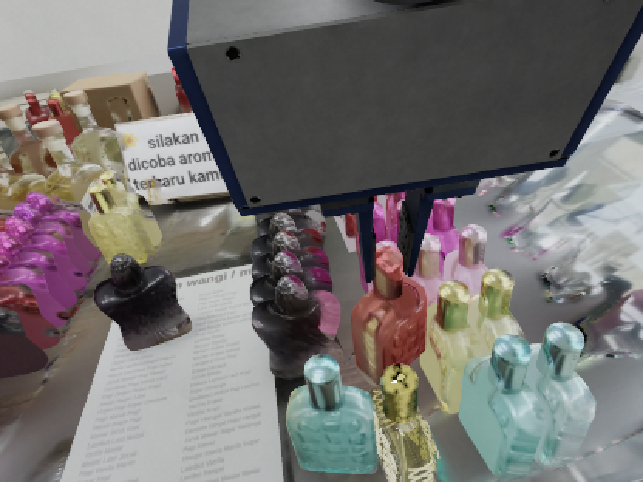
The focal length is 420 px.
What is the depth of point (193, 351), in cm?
43.3
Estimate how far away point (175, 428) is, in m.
0.364
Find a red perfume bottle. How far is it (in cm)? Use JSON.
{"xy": [398, 302], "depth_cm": 29.8}
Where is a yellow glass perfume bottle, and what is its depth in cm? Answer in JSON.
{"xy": [407, 462], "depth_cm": 25.1}
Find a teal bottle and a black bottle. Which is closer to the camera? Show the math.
Teal bottle: pixel (517, 419), depth ~ 25.8 cm
Black bottle: pixel (135, 314), depth ~ 41.5 cm
Comparison: 25.8 < 41.5
Answer: teal bottle
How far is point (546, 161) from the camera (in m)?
0.191
